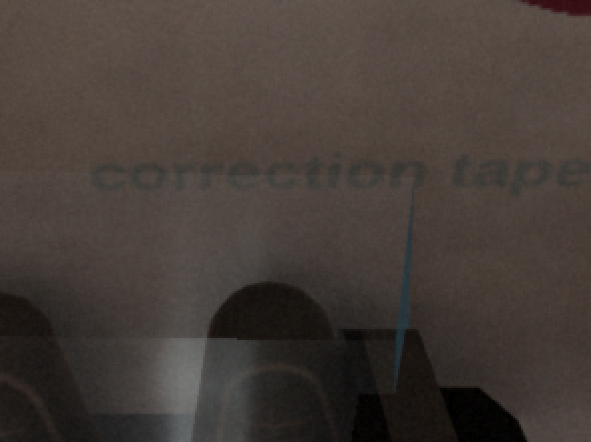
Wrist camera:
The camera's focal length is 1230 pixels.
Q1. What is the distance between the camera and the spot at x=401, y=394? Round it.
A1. about 10 cm

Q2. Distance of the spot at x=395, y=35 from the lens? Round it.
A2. about 9 cm

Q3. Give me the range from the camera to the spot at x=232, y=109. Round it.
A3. about 10 cm

